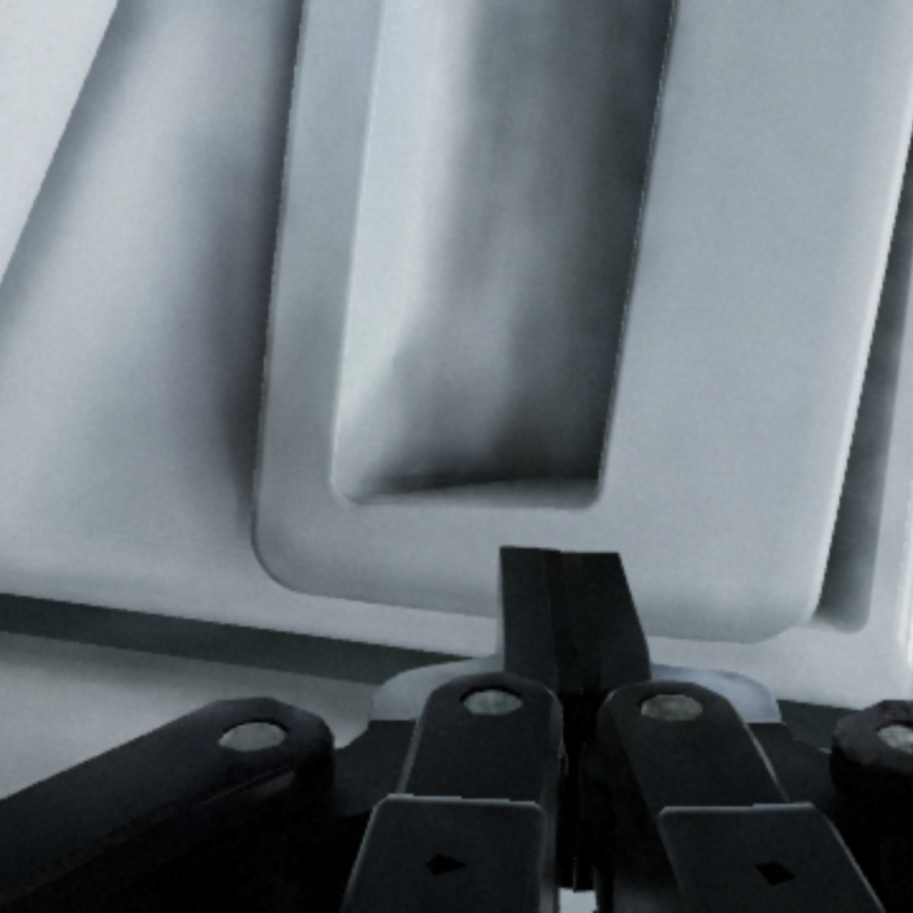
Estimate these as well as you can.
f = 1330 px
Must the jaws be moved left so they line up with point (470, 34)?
yep
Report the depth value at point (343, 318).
21.5 cm
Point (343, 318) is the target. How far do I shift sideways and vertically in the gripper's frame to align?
3.2 cm to the left, 2.5 cm up
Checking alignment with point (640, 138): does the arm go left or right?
right
